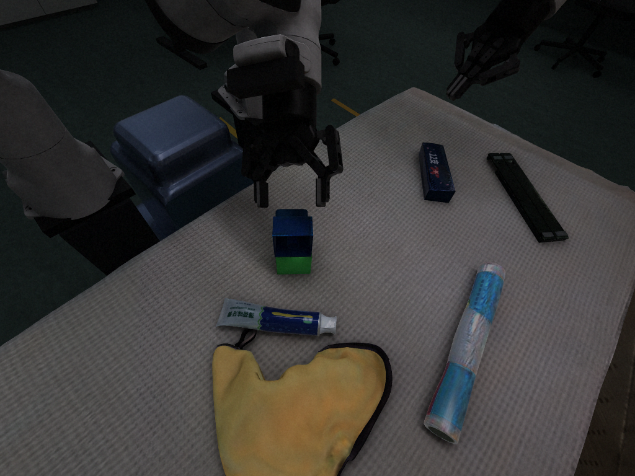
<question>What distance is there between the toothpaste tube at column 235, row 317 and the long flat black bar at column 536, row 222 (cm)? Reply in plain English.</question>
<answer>Straight line: 66 cm.</answer>
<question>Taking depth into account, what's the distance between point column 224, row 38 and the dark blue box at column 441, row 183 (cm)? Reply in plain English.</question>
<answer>It comes to 51 cm.</answer>
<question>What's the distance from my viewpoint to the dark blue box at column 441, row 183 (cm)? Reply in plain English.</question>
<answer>66 cm, roughly.</answer>
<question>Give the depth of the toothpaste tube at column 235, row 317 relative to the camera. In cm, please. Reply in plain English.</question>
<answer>47 cm or so.</answer>
